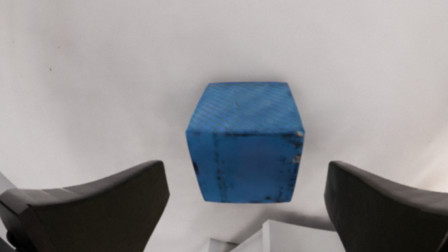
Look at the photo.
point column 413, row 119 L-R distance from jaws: right: 0.139 meters
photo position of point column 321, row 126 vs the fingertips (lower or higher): higher
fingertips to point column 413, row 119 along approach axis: 0.048 meters
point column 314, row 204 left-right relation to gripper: right
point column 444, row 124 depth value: 0.137 meters
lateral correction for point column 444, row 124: right: 0.192 meters
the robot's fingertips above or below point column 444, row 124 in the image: below
